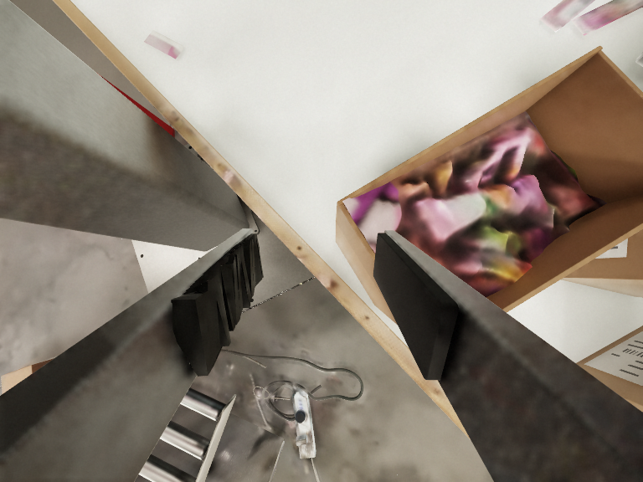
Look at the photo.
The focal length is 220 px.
Input: nearest to the jaws — point 161,194 or point 582,212?
Output: point 582,212
Input: Estimate how much forward motion is left before the fingertips draw even with point 642,356. Measure in m.
Output: 0.102 meters
Input: On the wrist camera, does the arm need to shift up or down to be pointed dead at point 642,356?
Output: down
Input: To get my fingers lined up with point 642,356, which way and how far do I move sideways, in m?
Output: right: 0.360 meters
